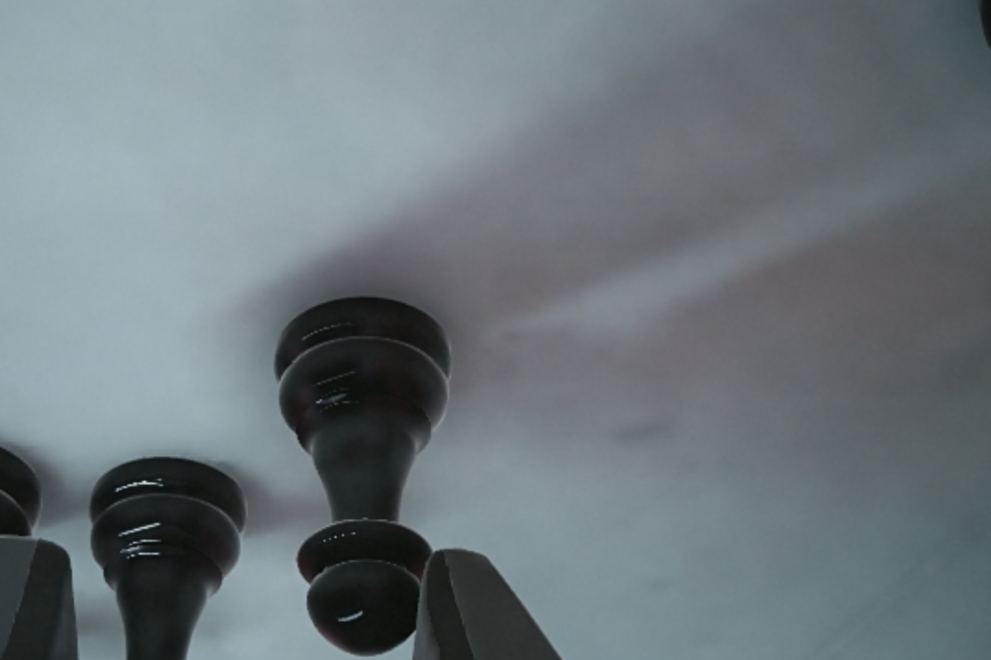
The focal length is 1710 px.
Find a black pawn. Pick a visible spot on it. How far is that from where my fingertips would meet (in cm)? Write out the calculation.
Where the fingertips would meet: pixel (239, 633), depth ≈ 10.3 cm
Black pawn: pixel (396, 385), depth ≈ 11.1 cm
Forward = object depth - fingertip depth = 11.1 - 10.3 = 0.8 cm
Right of the fingertips ≈ 1.0 cm
Down from the fingertips ≈ -1.5 cm
Total distance = √(forward² + right² + down²) = √(0.8² + 1.0² + (-1.5)²) = 2.0 cm
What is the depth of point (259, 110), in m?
0.101
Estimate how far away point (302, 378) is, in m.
0.112
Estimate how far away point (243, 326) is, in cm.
11.7
